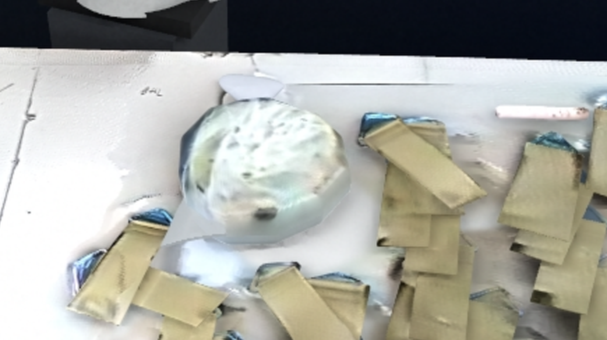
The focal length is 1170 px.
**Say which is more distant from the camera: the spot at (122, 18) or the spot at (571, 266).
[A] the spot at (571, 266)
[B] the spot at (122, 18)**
[B]

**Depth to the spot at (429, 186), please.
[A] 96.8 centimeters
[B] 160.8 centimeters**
[A]

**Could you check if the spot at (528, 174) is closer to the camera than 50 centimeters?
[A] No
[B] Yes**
[A]

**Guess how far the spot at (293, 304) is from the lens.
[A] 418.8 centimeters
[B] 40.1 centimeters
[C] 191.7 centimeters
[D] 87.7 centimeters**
[D]

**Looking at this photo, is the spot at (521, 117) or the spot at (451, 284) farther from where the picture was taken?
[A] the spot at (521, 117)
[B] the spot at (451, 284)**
[A]

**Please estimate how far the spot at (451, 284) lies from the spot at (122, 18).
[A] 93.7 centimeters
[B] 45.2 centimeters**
[B]

